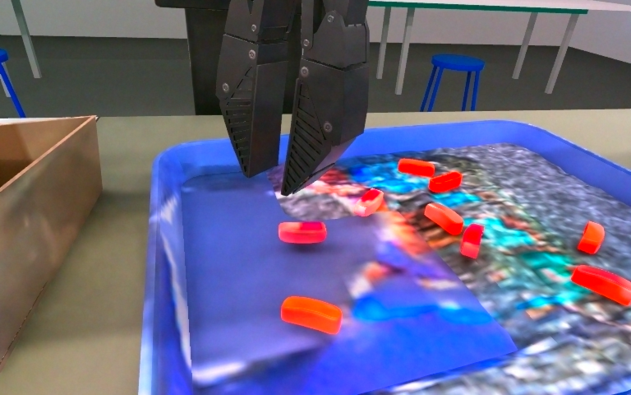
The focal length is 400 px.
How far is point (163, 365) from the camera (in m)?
0.176
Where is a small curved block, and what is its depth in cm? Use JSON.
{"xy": [297, 234], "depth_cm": 27.7}
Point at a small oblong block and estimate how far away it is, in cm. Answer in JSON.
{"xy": [366, 201], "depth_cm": 31.4}
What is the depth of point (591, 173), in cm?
38.7
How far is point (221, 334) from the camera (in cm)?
22.1
